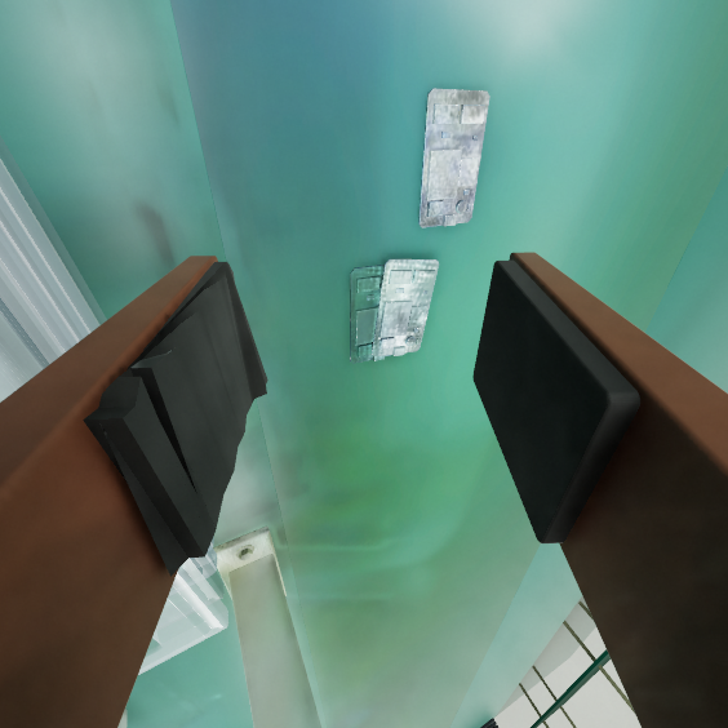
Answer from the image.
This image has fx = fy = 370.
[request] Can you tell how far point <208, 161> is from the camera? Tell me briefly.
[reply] The depth of point <208, 161> is 14.7 cm.
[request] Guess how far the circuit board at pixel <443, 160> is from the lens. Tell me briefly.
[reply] The range from the camera to the circuit board at pixel <443, 160> is 18.2 cm.
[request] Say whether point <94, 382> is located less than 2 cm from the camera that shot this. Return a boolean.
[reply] False
